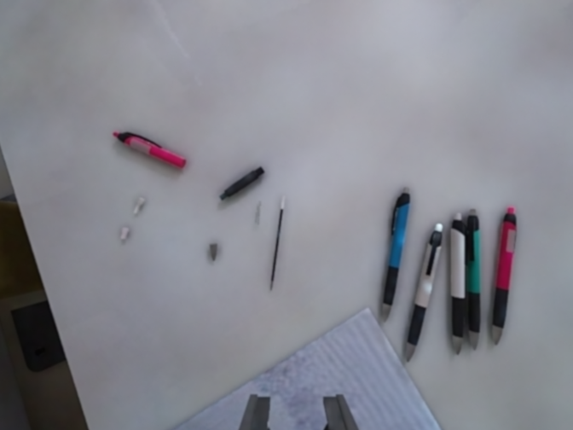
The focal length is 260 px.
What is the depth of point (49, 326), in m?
0.636
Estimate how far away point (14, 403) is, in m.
0.498
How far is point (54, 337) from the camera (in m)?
0.632
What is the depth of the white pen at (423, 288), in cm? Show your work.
Actual size ≈ 13.8 cm
Opposite edges: (407, 362), (439, 224)
Apparent size = √((439 − 407)² + (362 − 224)²) = 142 px
Distance from the camera = focal length × actual size / apparent size = 260 × 13.8 / 142 = 25.3 cm
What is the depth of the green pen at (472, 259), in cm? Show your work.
Actual size ≈ 13.8 cm
Opposite edges: (472, 209), (474, 350)
Apparent size = √((474 − 472)² + (350 − 209)²) = 141 px
Distance from the camera = focal length × actual size / apparent size = 260 × 13.8 / 141 = 25.4 cm
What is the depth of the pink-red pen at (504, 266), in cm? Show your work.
Actual size ≈ 13.8 cm
Opposite edges: (496, 345), (511, 207)
Apparent size = √((511 − 496)² + (345 − 207)²) = 139 px
Distance from the camera = focal length × actual size / apparent size = 260 × 13.8 / 139 = 25.8 cm
